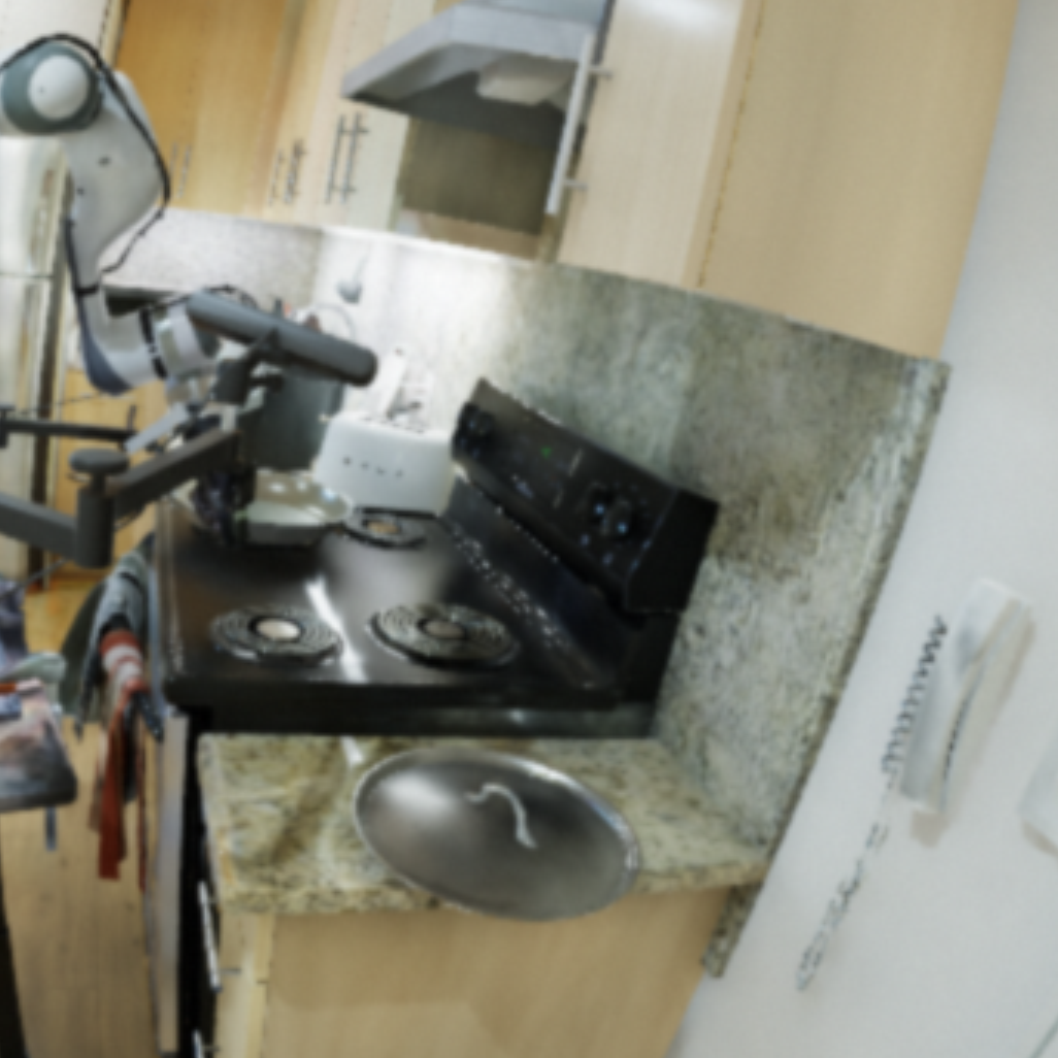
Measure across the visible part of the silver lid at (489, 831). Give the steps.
Actual size ≈ 31.4 cm
Endpoints: (356, 787), (637, 881)
Size in the image = √((637 - 356)² + (881 - 787)²) = 296 px
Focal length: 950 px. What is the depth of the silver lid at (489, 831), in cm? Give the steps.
Distance from the camera = focal length × actual size / size in the image = 950 × 31.4 / 296 = 100.8 cm
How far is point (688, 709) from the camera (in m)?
1.22
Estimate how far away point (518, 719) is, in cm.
121.1
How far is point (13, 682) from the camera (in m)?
1.00
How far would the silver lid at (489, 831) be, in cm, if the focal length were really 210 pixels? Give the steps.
Distance from the camera = focal length × actual size / size in the image = 210 × 31.4 / 296 = 22.3 cm
